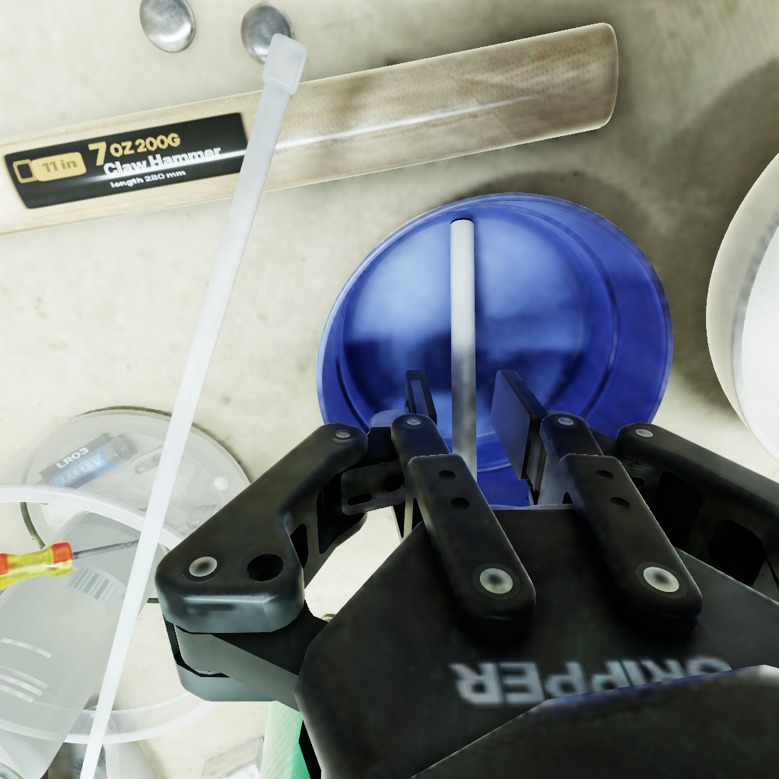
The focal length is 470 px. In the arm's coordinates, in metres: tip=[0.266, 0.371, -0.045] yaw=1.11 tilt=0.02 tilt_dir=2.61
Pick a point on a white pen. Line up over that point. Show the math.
White pen: pixel (464, 264)
Going straight down, the gripper lands at: (448, 371)
Gap right in the picture ≈ -0.001 m
Gap up in the picture ≈ 0.044 m
Picture right, in the arm's axes = (cos(yaw), sin(yaw)) = (cos(1.11), sin(1.11)) = (0.445, 0.896)
Picture up, in the arm's axes = (-sin(yaw), cos(yaw)) = (-0.896, 0.445)
Move = gap right × picture right + gap up × picture up = -0.001 × (0.445, 0.896) + 0.044 × (-0.896, 0.445) = (-0.040, 0.019) m
Target = tip + move = (0.266, 0.371) + (-0.040, 0.019) = (0.226, 0.390) m
Length of the move = √((-0.040)² + 0.019²) = 0.044 m
Lined up before the move (within 0.02 m)? 0.044 ≥ 0.02, so no
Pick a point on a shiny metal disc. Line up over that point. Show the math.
Shiny metal disc: pixel (168, 26)
Going straight down, the gripper lands at: (448, 371)
Gap right in the picture ≈ -0.093 m
Gap up in the picture ≈ 0.110 m
Picture right, in the arm's axes = (cos(yaw), sin(yaw)) = (cos(1.11), sin(1.11)) = (0.445, 0.896)
Picture up, in the arm's axes = (-sin(yaw), cos(yaw)) = (-0.896, 0.445)
Move = gap right × picture right + gap up × picture up = -0.093 × (0.445, 0.896) + 0.110 × (-0.896, 0.445) = (-0.140, -0.034) m
Target = tip + move = (0.266, 0.371) + (-0.140, -0.034) = (0.126, 0.337) m
Length of the move = √((-0.140)² + (-0.034)²) = 0.144 m
Lined up before the move (within 0.02 m)? 0.144 ≥ 0.02, so no
